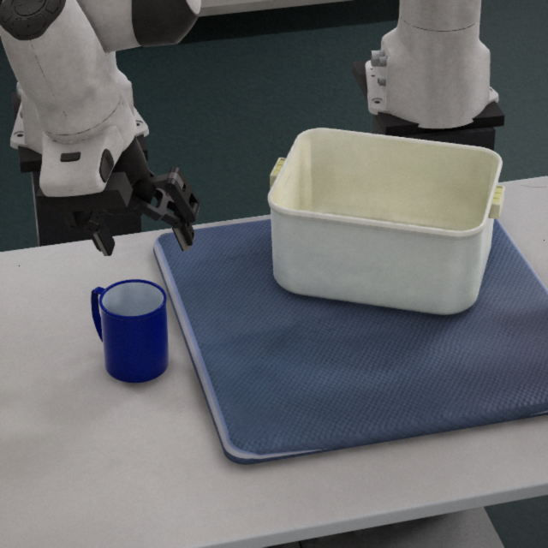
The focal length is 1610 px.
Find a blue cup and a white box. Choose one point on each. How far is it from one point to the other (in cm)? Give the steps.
Blue cup: pixel (117, 328), depth: about 171.6 cm
White box: pixel (406, 232), depth: about 176.7 cm
Difference in the image plane: about 32.9 cm
Depth difference = 176.7 - 171.6 = 5.1 cm
Distance = sqrt(difference in the image plane^2 + depth difference^2) = sqrt(32.9^2 + 5.1^2) = 33.3 cm
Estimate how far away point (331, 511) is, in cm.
158.7
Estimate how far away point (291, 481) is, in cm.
162.4
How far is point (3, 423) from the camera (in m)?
1.701
